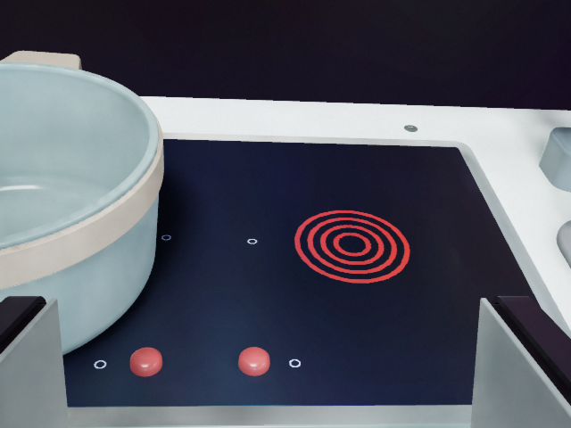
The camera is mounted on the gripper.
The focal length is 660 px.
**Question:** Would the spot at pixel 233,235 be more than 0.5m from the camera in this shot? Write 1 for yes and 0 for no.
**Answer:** 0

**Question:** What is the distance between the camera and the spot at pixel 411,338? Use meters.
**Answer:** That's 0.239m.

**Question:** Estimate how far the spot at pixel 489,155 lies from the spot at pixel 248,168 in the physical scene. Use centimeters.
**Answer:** Roughly 13.3cm in a straight line.

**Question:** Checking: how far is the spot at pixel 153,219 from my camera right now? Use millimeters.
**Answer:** I'd say 230mm.

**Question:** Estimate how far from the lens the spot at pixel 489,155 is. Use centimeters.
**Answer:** Looks like 35.6cm.

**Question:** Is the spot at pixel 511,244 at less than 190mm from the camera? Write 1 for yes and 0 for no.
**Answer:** 0

